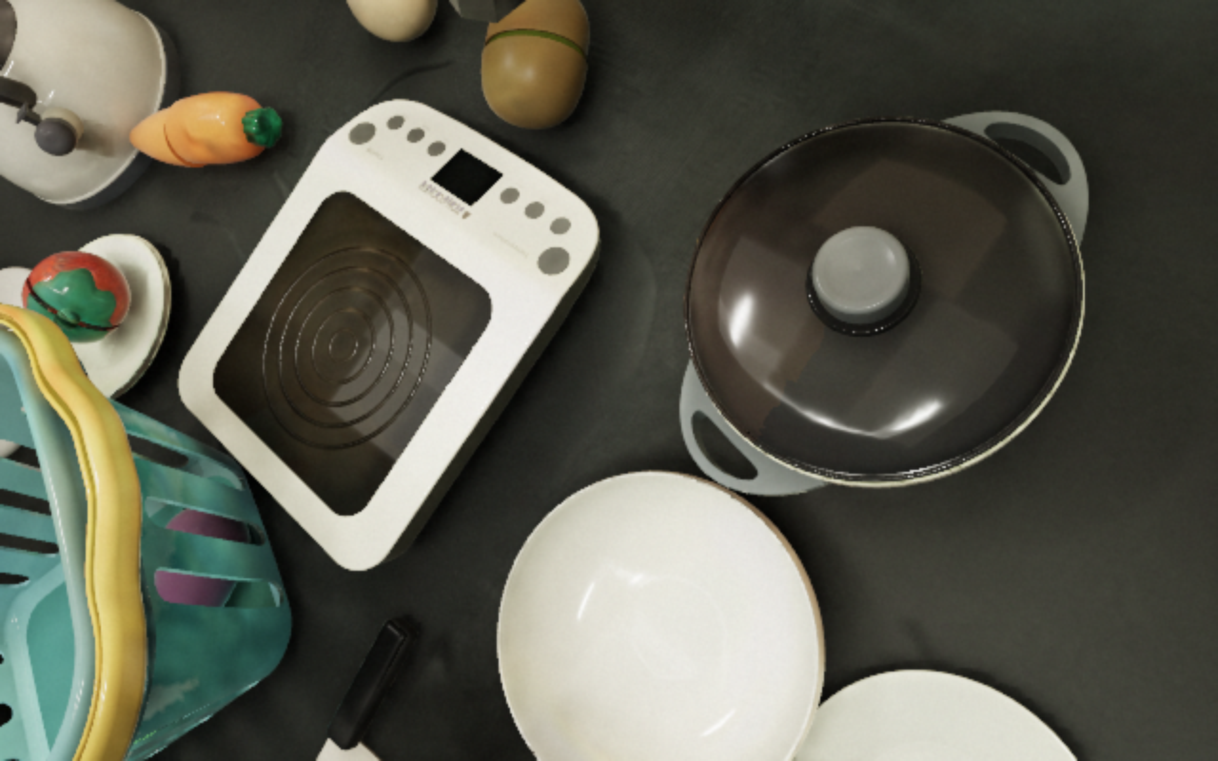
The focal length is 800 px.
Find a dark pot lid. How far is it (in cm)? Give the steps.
Pixel: (965, 265)
Edge pixels: (683, 299), (1082, 299)
Size in the image = 1082 − 683 = 399 px
True size ≈ 11.4 cm
Distance = focal length × true size ÷ size in the image = 800 × 11.4 ÷ 399 = 22.9 cm
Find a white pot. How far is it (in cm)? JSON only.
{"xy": [773, 470], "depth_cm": 25.6}
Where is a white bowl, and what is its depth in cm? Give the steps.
Pixel: (651, 560)
Edge pixels: (498, 616), (820, 616)
Size in the image = 820 − 498 = 322 px
True size ≈ 11.7 cm
Distance = focal length × true size ÷ size in the image = 800 × 11.7 ÷ 322 = 29.1 cm
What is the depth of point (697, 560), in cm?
30.4
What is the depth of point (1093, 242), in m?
0.279
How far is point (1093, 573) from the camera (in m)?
0.260
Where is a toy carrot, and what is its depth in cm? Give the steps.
Pixel: (208, 126)
Edge pixels: (166, 127), (281, 127)
Size in the image = 281 − 166 = 115 px
True size ≈ 6.1 cm
Distance = focal length × true size ÷ size in the image = 800 × 6.1 ÷ 115 = 42.4 cm
